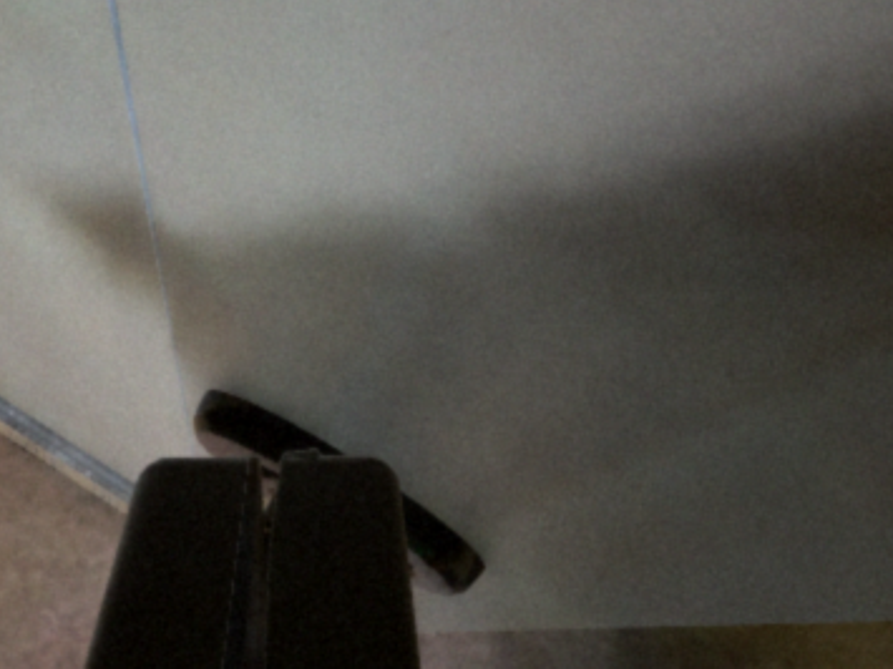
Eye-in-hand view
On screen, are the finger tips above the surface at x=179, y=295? no
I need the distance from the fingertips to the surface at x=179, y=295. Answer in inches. 5.2 inches
